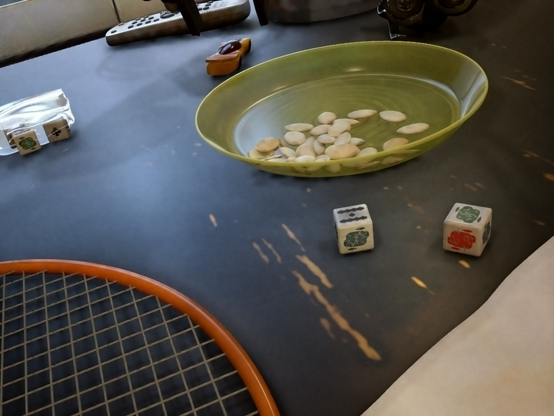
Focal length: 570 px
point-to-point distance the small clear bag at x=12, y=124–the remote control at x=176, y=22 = 248 millimetres
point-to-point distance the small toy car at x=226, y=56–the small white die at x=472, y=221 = 305 millimetres
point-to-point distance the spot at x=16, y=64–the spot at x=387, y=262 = 559 millimetres
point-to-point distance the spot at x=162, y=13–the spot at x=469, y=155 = 433 millimetres
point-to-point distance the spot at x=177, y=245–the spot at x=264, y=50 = 296 millimetres
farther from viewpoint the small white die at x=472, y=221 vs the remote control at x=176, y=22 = the remote control
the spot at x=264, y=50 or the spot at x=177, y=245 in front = the spot at x=177, y=245
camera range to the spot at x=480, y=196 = 286 millimetres
